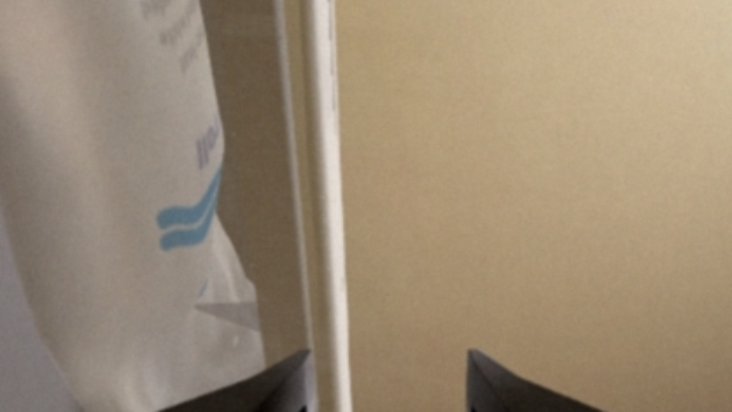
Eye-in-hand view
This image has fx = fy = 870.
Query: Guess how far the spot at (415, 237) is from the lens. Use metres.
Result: 1.74 m.
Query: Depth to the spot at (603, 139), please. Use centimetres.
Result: Maybe 172 cm.
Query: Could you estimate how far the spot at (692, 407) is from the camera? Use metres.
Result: It's about 1.93 m away.
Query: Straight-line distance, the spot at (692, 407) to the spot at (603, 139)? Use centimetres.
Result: I get 69 cm.
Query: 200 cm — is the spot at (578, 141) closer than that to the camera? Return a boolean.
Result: true
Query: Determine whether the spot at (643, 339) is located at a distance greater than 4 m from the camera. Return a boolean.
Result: false
